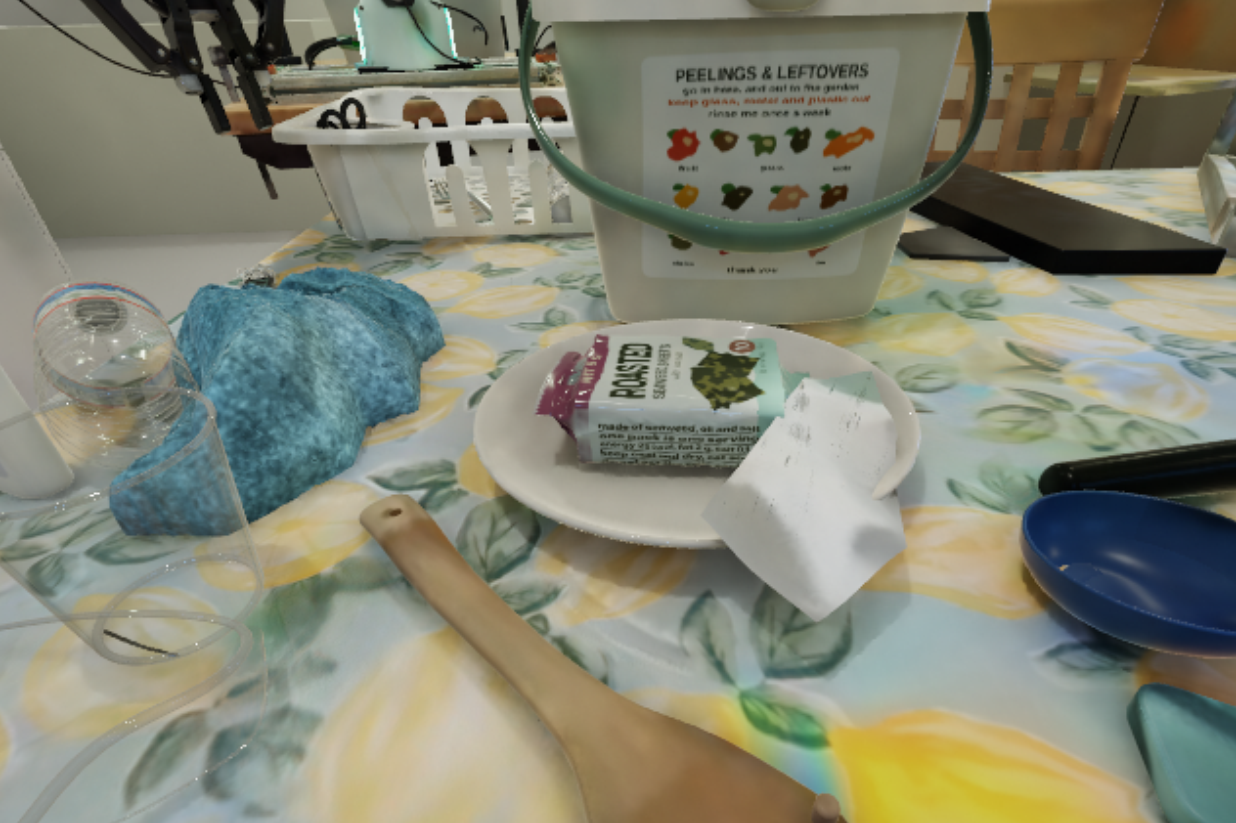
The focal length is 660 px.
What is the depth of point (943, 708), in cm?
22.0
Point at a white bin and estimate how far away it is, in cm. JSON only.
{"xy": [838, 81], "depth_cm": 37.4}
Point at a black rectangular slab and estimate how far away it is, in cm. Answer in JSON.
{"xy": [1090, 237], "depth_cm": 57.2}
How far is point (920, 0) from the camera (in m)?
0.348
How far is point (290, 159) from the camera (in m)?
1.070
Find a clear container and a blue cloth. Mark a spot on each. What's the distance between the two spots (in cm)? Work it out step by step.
Clear container: pixel (139, 460), depth ≈ 26.1 cm
Blue cloth: pixel (360, 341), depth ≈ 36.9 cm
Offset across the image ≈ 8.3 cm
Depth offset = 36.9 - 26.1 = 10.8 cm
Distance = sqrt(offset across the image^2 + depth offset^2) = sqrt(8.3^2 + 10.8^2) = 13.6 cm
